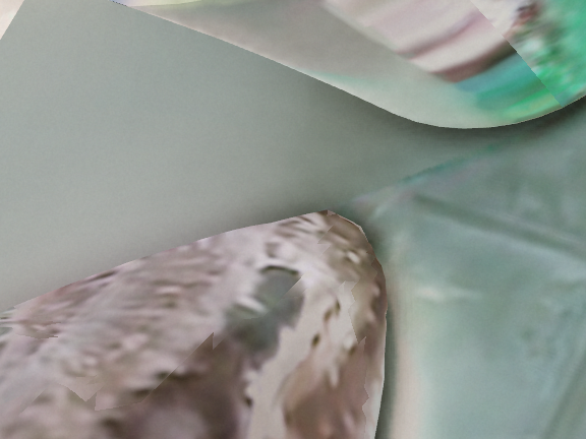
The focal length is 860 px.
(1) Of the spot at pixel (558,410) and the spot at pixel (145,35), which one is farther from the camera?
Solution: The spot at pixel (145,35)
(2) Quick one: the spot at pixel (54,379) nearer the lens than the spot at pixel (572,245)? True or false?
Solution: True
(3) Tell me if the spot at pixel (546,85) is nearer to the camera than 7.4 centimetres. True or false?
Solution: False
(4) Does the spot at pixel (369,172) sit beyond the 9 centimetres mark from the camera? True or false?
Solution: True
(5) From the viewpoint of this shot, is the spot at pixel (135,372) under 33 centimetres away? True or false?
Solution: True
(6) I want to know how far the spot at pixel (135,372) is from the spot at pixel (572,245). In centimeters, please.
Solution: 9 centimetres
